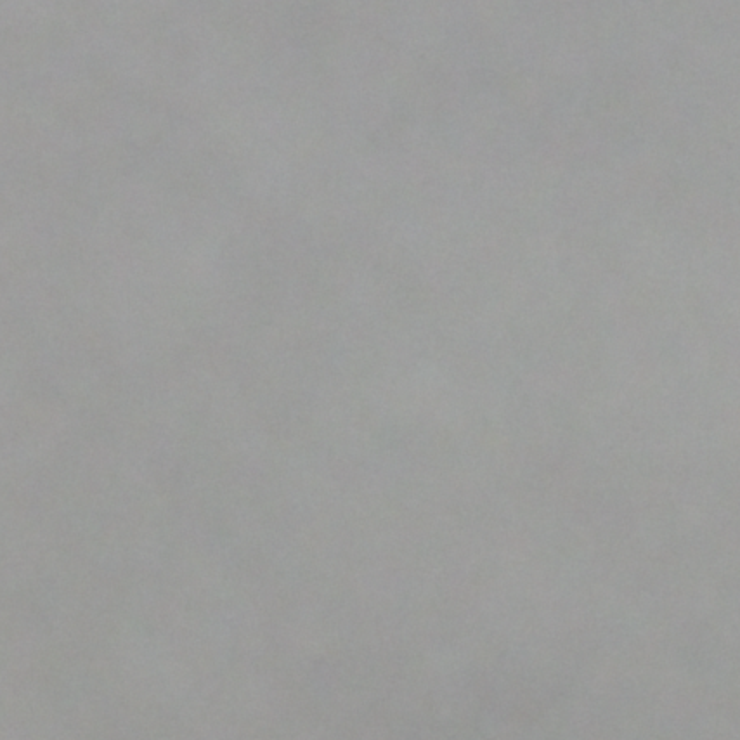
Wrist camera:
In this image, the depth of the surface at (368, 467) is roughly 4.9 inches.
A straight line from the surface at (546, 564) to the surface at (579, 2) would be 1.8 inches long.
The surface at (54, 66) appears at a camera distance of 5.0 inches.
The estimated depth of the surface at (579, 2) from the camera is 4.6 inches.
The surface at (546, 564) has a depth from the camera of 4.7 inches.
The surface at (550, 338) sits 4.7 inches from the camera.
